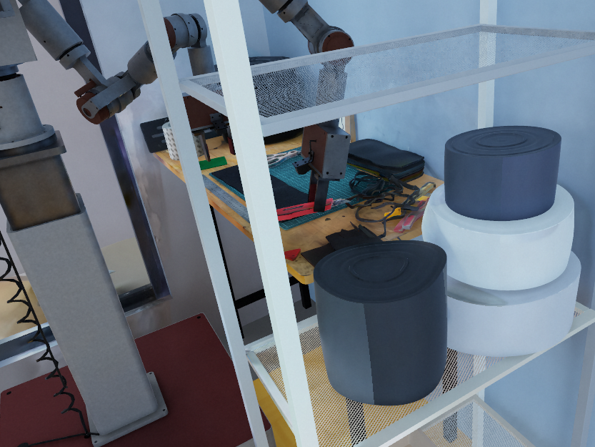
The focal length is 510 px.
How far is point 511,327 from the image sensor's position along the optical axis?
75.3cm

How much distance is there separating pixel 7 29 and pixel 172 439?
927 millimetres

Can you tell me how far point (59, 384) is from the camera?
1.507 m

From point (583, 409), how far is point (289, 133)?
43.34 inches

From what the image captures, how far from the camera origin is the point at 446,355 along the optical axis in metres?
0.784

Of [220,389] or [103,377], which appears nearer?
[103,377]

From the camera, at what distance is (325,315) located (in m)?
0.732

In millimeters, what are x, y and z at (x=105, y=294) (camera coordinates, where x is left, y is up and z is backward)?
(415, -154, -1167)

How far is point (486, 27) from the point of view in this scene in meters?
0.860

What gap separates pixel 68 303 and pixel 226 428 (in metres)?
0.466

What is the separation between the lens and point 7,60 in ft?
2.897

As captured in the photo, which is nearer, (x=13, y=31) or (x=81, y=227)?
(x=13, y=31)

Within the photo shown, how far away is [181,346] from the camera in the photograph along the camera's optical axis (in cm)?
156.9

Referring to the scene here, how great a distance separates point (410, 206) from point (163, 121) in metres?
0.975

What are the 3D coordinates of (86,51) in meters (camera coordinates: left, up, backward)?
(0.516, 0.425, -1.321)

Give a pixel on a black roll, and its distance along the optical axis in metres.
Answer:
(378,355), 0.705 metres

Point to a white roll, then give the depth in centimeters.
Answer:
(539, 255), 74.2 centimeters

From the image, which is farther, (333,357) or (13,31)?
(13,31)

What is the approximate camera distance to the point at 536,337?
0.768 m
